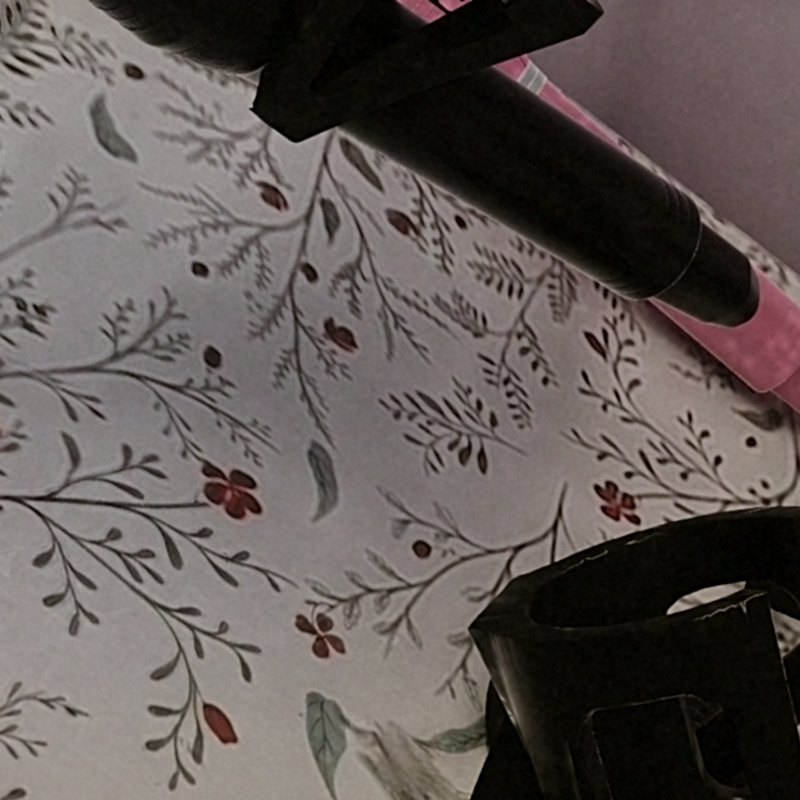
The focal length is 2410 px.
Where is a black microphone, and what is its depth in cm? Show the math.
Position in the image: (595, 201)
Edges: (532, 243), (596, 134)
Size in pixels = sqrt((596 - 532)**2 + (243 - 134)**2) = 126 px
Actual size ~ 3.2 cm
Depth = focal length * actual size / size in pixels = 2410 * 3.2 / 126 = 61.2 cm
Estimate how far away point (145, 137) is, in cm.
72.1
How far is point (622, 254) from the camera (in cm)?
62.7
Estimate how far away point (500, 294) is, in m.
0.79
